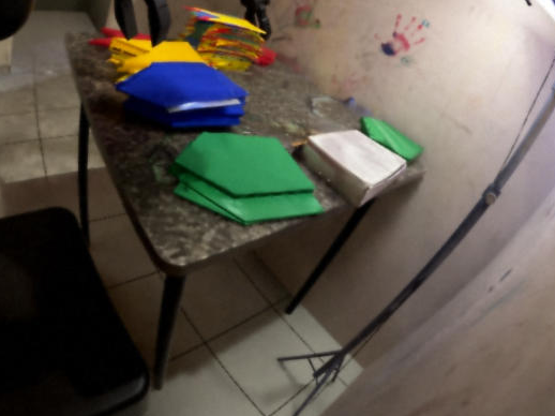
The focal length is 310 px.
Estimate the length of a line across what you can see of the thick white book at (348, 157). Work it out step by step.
Real span ≈ 15.1 cm
Edge pixels: (320, 134), (385, 187)
Span in pixels = √((385 - 320)² + (187 - 134)²) = 84 px
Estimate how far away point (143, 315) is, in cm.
86.3
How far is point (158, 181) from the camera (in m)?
0.33
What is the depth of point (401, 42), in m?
0.79
